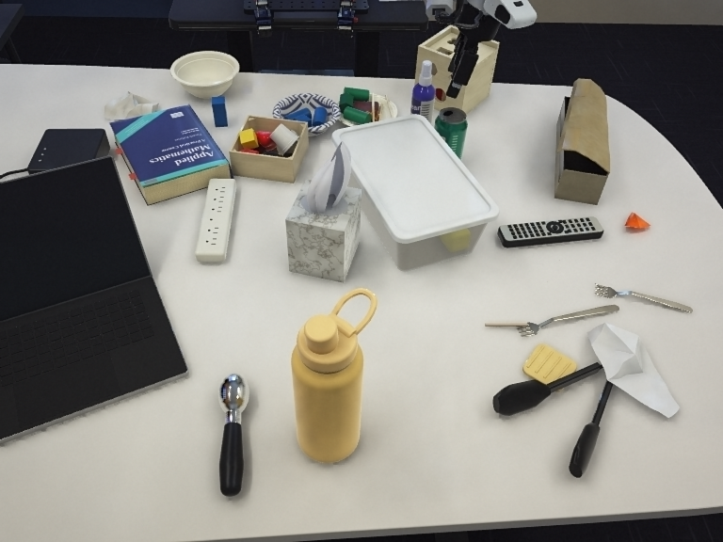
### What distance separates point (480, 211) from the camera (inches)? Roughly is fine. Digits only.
44

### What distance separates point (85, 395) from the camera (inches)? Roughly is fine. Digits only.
37

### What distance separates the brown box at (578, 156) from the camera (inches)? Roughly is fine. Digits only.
52

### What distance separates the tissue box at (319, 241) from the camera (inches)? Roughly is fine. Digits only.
42

